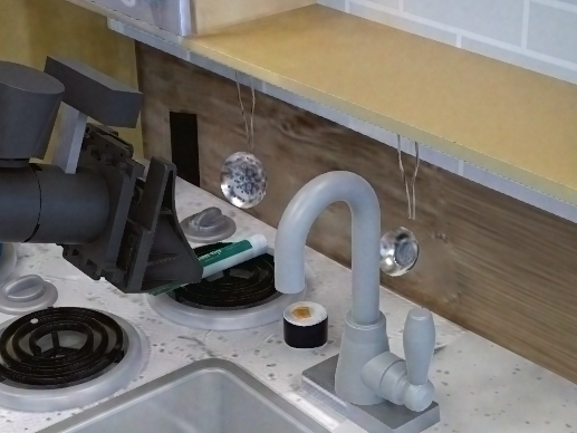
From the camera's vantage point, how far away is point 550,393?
0.90m

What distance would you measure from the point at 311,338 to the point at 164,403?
12.3 cm

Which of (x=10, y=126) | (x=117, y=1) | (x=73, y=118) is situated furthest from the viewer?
(x=117, y=1)

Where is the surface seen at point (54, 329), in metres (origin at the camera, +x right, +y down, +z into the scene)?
(-0.183, 0.089, 0.962)

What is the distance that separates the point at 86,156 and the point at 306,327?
0.21 m

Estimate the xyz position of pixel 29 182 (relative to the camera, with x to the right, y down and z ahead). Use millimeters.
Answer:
(-177, -23, 841)

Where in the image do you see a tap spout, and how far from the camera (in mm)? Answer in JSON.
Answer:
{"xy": [287, 240], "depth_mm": 768}

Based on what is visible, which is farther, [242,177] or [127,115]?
[242,177]

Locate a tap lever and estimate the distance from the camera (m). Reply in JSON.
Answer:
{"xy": [417, 345], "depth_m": 0.807}

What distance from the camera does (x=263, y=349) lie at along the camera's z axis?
95.7 centimetres

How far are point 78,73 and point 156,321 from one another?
23.6cm

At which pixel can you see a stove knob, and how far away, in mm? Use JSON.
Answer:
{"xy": [29, 288], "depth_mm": 1029}

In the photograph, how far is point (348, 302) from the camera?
1.02m

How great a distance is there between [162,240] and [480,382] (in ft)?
0.85

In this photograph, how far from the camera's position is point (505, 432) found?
0.86 meters

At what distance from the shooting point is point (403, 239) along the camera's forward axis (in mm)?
953

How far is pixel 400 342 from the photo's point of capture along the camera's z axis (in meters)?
0.96

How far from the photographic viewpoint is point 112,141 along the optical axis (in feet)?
2.94

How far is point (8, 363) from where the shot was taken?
91.9cm

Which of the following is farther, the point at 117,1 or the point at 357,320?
the point at 117,1

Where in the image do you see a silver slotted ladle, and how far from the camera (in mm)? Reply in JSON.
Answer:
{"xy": [252, 161], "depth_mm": 1075}
